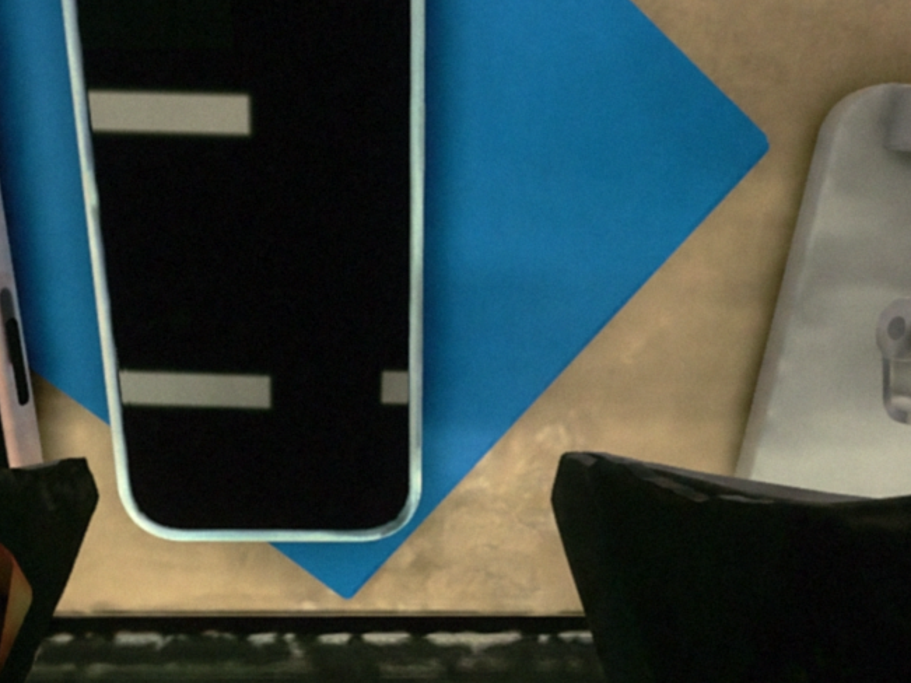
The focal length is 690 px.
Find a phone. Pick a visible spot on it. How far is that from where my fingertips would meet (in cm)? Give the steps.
Where the fingertips would meet: at (335, 439), depth ≈ 13.1 cm
Phone: at (283, 399), depth ≈ 16.5 cm
Forward = object depth - fingertip depth = 16.5 - 13.1 = 3.4 cm
Right of the fingertips ≈ -1.5 cm
Down from the fingertips ≈ -0.6 cm
Distance = √(forward² + right² + down²) = √(3.4² + (-1.5)² + (-0.6)²) = 3.8 cm
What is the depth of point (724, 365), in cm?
18.0
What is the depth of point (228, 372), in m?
0.163
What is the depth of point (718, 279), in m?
0.174
